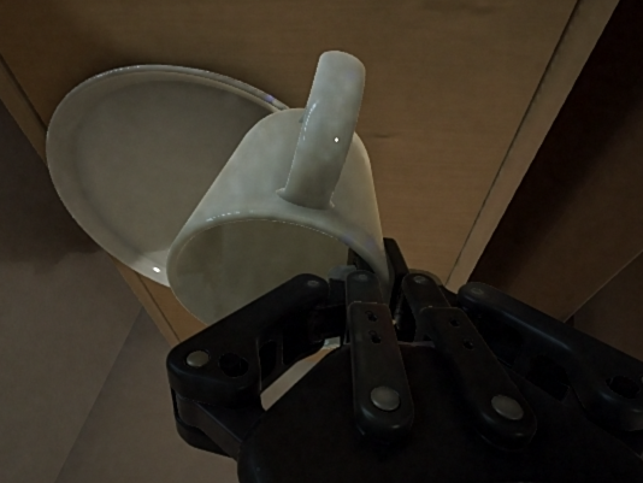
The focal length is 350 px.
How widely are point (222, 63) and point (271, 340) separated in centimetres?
19.6

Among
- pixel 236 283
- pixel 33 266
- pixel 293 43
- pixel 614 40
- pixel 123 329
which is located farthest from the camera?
pixel 123 329

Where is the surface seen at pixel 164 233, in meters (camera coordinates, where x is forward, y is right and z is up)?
(0.341, -0.156, 0.008)

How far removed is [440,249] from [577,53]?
176 mm

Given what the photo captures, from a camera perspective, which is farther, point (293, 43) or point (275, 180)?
point (293, 43)

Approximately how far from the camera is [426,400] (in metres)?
0.08

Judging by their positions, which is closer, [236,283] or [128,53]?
[236,283]

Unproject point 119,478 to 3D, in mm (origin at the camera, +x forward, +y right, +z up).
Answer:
(466, -278, -327)

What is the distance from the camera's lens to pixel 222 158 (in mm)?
270

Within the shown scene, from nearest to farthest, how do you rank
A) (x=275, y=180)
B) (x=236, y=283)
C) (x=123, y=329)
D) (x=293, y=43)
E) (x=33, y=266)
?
(x=275, y=180)
(x=236, y=283)
(x=293, y=43)
(x=33, y=266)
(x=123, y=329)

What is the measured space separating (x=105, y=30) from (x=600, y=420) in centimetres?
29.8

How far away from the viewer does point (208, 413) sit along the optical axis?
0.08 metres

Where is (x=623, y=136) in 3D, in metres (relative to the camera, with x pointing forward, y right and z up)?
(0.290, 0.238, 0.082)

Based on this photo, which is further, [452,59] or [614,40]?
[614,40]

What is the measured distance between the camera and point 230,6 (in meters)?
0.20

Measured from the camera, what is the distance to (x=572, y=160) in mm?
330

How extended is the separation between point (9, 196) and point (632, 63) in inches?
23.12

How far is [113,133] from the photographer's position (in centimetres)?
26.1

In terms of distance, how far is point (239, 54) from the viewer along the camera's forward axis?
0.729ft

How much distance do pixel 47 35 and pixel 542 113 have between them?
1.058 feet

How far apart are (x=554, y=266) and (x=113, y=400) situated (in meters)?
0.64

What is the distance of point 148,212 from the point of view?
1.055 feet

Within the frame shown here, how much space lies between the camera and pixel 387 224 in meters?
0.32
